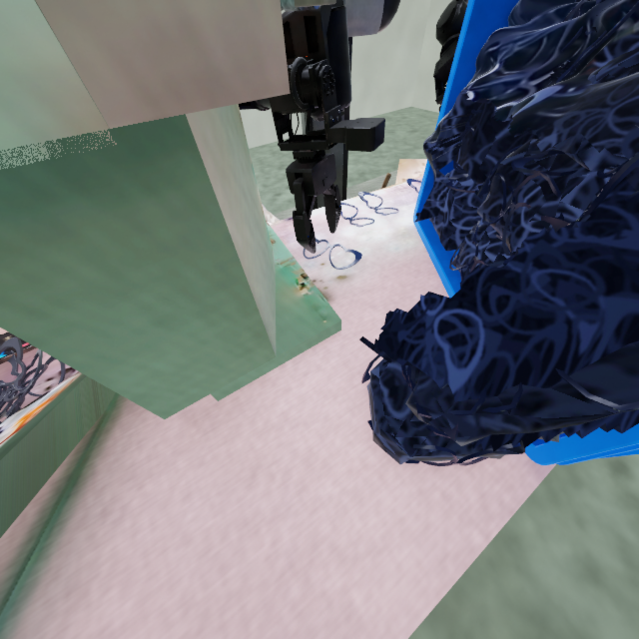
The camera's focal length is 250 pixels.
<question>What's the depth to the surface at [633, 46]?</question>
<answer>Approx. 23 centimeters</answer>
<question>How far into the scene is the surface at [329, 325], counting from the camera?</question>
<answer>Approx. 39 centimeters</answer>
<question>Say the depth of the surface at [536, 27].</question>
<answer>Approx. 33 centimeters</answer>
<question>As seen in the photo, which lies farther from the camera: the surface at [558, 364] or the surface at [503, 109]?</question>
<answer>The surface at [503, 109]</answer>
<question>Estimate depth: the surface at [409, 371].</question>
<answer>Approx. 26 centimeters</answer>
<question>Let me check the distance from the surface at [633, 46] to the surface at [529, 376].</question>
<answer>Approx. 33 centimeters</answer>
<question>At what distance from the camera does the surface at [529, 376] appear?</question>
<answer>Approx. 17 centimeters</answer>
